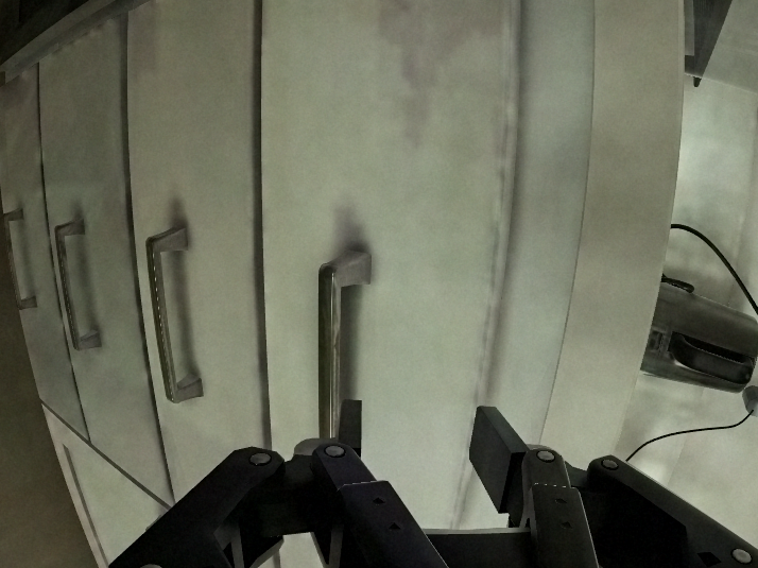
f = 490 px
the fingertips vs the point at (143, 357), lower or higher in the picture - lower
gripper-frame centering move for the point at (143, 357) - left 223mm, down 65mm
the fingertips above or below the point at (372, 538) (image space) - above
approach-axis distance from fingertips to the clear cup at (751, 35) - 37mm
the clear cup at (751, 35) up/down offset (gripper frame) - up 189mm
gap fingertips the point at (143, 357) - 366mm
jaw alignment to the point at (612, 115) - right 80mm, up 119mm
